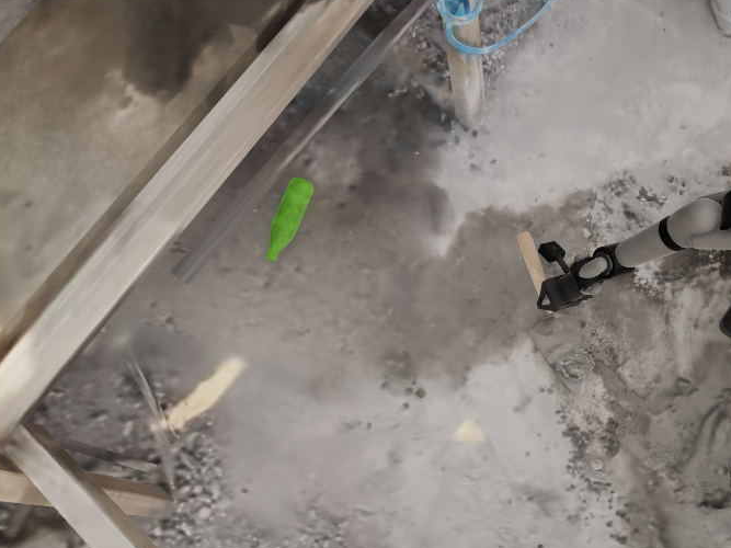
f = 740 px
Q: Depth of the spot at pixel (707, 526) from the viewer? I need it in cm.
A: 151 centimetres
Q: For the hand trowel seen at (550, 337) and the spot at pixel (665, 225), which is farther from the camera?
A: The hand trowel seen at (550, 337)
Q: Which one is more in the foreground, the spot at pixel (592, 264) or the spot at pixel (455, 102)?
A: The spot at pixel (592, 264)
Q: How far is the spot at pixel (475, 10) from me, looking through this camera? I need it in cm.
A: 123 centimetres
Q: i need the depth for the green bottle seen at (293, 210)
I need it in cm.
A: 184 centimetres
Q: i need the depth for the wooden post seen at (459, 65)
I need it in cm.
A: 162 centimetres
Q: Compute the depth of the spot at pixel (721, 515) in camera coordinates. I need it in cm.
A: 151 centimetres
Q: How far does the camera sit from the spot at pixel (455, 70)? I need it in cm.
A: 166 centimetres
